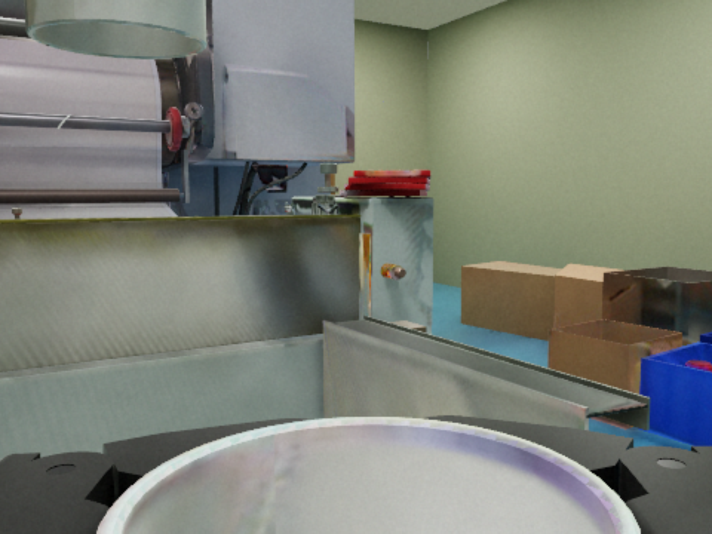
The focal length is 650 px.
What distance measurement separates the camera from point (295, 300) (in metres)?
0.613

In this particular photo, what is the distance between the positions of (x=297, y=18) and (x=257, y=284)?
3.206 feet

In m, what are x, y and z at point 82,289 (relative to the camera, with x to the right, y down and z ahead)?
(-0.214, 0.018, 0.521)

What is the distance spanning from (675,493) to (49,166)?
47.60 inches

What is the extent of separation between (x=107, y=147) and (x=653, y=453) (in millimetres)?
1199

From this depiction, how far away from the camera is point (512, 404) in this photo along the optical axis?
394mm

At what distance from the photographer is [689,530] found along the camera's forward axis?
0.112m

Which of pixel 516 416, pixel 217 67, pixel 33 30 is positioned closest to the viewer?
pixel 33 30

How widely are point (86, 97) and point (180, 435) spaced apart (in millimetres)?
1147

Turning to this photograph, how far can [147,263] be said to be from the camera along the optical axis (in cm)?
54.3

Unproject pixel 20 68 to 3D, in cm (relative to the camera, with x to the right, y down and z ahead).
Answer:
(-56.9, -33.6, 112.9)

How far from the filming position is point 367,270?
631mm

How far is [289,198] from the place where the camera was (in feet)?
5.721

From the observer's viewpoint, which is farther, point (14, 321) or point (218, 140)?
point (218, 140)

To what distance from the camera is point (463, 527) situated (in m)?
0.147

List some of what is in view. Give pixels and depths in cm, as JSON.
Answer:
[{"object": "brown guide roller", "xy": [5, 196], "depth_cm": 109.2}, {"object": "red block", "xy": [387, 180], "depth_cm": 60.9}]

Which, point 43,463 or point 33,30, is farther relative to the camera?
point 33,30

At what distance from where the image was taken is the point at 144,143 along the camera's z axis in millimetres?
1228
